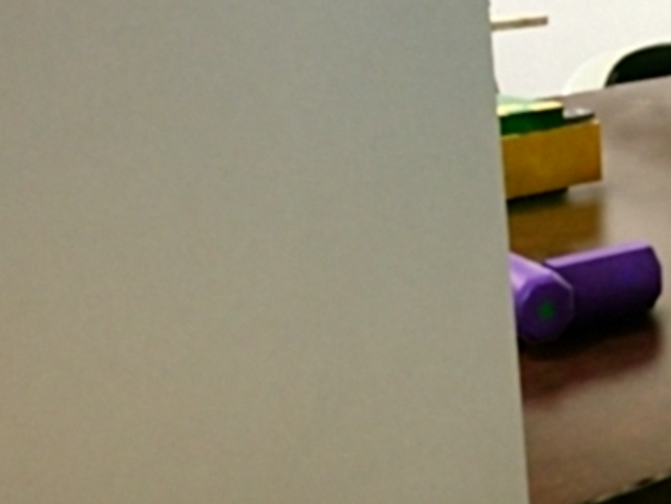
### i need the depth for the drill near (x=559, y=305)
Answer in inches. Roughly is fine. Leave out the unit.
17

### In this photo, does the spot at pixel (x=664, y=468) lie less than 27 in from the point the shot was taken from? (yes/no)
Yes.

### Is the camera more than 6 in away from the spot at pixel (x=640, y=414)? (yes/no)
Yes.

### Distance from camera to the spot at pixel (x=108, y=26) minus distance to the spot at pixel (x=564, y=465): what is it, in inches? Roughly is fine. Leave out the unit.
-5

